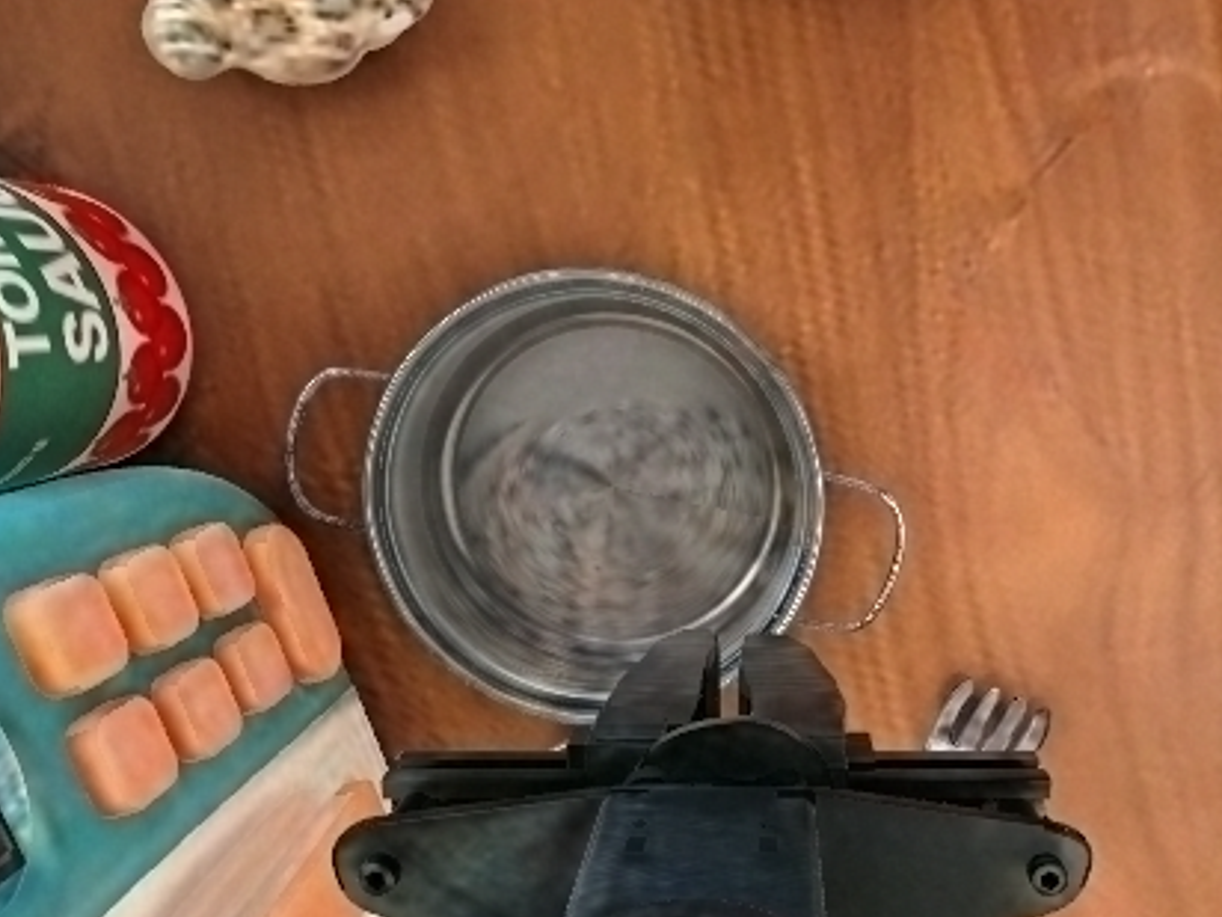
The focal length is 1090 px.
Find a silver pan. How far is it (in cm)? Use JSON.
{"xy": [556, 529], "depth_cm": 26.6}
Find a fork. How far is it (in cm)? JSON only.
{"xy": [974, 722], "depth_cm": 27.5}
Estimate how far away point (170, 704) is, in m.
0.19
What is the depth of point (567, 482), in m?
0.26
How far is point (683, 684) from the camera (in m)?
0.17
